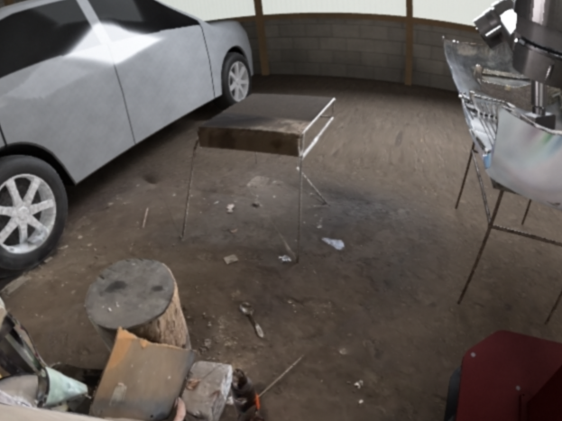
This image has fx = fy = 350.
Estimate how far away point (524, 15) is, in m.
0.199
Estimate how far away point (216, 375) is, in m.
1.043
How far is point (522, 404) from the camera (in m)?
0.574
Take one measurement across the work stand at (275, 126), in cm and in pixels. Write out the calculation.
Physical size ~ 51.5 cm
Edges: (215, 116), (321, 135)
Apparent size = sqrt((321 - 215)**2 + (135 - 116)**2) = 108 px
